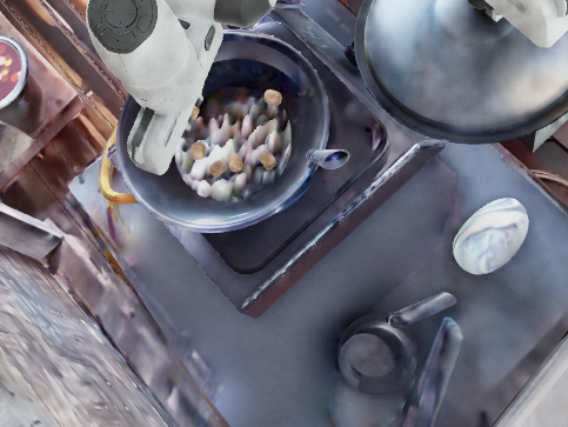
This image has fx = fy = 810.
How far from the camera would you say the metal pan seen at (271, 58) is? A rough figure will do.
approximately 42 in

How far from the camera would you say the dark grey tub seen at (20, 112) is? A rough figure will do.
approximately 48 in

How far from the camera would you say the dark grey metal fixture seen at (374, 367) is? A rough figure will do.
approximately 41 in

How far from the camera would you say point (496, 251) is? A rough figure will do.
approximately 41 in

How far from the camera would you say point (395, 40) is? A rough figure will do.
approximately 33 in

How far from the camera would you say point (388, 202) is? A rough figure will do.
approximately 45 in

